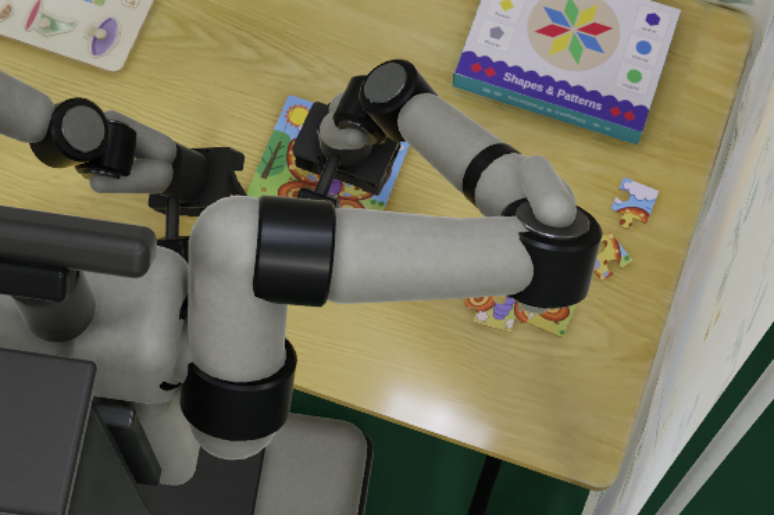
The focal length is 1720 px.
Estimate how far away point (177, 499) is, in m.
2.335
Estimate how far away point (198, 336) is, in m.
1.421
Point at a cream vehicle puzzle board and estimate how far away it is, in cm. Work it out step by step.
Position in the image: (85, 13)
Edge pixels: (3, 36), (137, 36)
Apparent span = 137 - 3 = 134 px
True span ≈ 15.2 cm
Distance = focal length * true span / apparent span = 1720 * 15.2 / 134 = 195.1 cm
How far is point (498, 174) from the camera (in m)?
1.528
